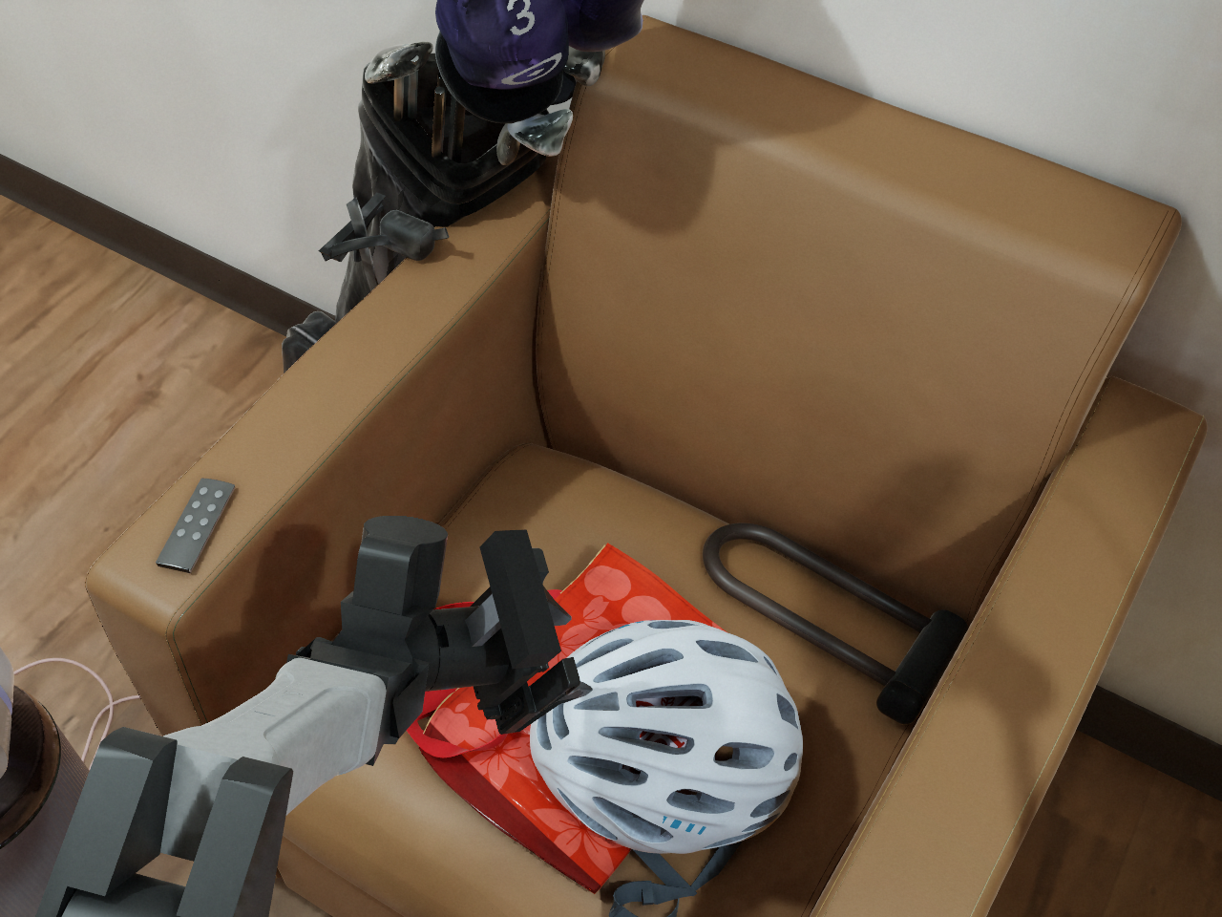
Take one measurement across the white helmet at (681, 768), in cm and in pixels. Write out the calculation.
Actual size ≈ 23.4 cm
Opposite edges: (613, 629), (727, 861)
Size in pixels = √((727 - 613)² + (861 - 629)²) = 258 px
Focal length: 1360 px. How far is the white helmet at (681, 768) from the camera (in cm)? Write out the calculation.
Distance from the camera = focal length · actual size / size in pixels = 1360 · 23.4 / 258 = 123.3 cm
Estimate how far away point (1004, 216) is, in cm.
119.4
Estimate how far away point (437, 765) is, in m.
1.261
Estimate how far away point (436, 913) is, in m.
1.264
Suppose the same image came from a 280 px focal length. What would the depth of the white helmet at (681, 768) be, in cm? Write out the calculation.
Distance from the camera = focal length · actual size / size in pixels = 280 · 23.4 / 258 = 25.4 cm
